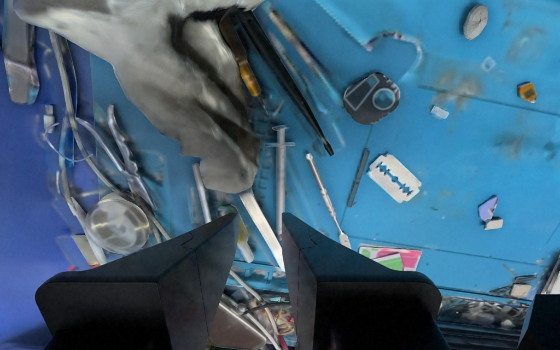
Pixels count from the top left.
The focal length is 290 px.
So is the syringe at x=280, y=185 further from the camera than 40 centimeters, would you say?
no

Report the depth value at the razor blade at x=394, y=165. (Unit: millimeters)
approx. 201 millimeters

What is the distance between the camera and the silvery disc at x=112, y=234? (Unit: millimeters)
approx. 206 millimeters

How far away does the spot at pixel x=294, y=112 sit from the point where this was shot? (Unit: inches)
approx. 7.4 inches

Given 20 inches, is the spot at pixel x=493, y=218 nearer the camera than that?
yes

